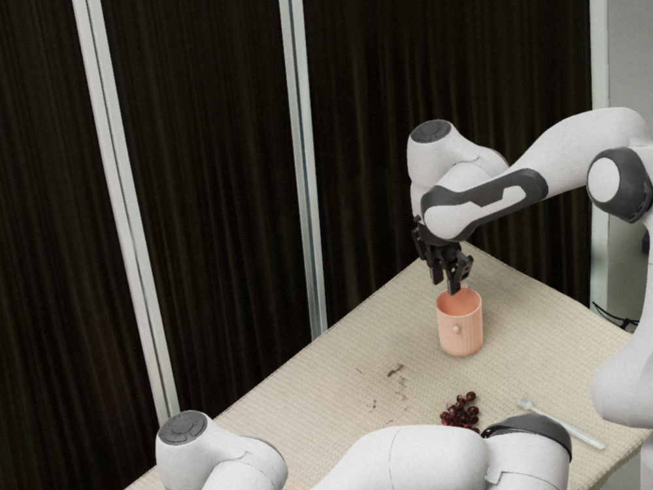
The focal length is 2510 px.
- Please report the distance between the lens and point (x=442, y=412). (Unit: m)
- Close to 4.24m.
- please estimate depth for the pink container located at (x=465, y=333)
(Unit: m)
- 4.35m or so.
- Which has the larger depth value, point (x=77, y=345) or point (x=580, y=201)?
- My answer is point (x=580, y=201).
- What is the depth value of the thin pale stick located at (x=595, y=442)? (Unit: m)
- Depth: 4.20m.
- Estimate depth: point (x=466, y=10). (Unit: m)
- That's 4.54m.
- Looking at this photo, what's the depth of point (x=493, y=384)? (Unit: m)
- 4.33m or so.
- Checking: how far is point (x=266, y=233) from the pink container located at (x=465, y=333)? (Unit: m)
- The distance is about 0.43m.
